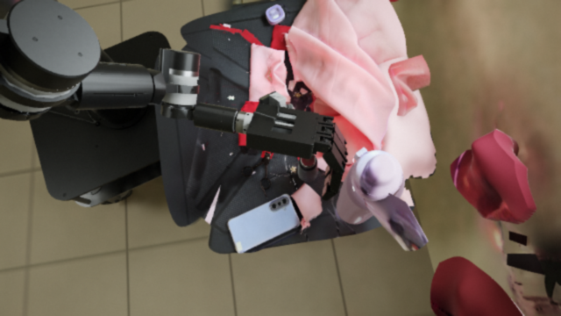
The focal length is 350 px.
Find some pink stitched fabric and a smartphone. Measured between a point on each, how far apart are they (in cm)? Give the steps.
Pink stitched fabric: at (272, 62), depth: about 99.2 cm
Smartphone: at (247, 236), depth: about 87.7 cm
Offset in the image plane: about 46.6 cm
Depth offset = 99.2 - 87.7 = 11.5 cm
Total distance = sqrt(offset in the image plane^2 + depth offset^2) = sqrt(46.6^2 + 11.5^2) = 48.0 cm
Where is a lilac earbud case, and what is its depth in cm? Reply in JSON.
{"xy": [279, 17], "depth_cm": 103.8}
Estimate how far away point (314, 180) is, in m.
0.920
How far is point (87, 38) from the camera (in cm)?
43.3
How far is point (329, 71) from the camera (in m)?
0.874
